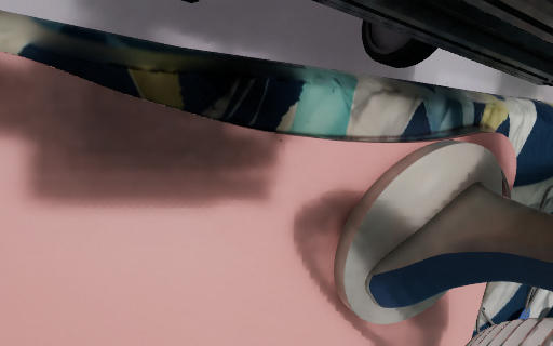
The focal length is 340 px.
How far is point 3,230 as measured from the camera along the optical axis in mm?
227

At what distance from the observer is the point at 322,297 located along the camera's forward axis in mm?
352

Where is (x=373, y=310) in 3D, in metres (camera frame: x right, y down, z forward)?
(0.101, 0.143, 0.356)

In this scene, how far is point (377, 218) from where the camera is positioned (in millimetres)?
329

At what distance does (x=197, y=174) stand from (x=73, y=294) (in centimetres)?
12.6

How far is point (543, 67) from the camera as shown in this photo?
373 mm

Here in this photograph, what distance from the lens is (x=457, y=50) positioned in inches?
13.97

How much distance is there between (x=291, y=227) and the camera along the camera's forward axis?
1.040 ft

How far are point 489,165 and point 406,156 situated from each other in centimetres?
10.6

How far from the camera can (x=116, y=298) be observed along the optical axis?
10.51 inches

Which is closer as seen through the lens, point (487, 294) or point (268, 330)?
point (268, 330)

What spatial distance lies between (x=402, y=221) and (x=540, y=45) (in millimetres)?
241

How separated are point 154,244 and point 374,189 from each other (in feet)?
0.68

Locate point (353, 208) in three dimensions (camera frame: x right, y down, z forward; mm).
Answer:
(77, 35, 342)

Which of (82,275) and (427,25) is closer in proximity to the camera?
(82,275)

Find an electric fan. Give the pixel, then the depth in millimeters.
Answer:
(440, 207), 352 millimeters

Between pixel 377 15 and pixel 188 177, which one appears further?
pixel 377 15

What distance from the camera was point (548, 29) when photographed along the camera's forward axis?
0.27 m
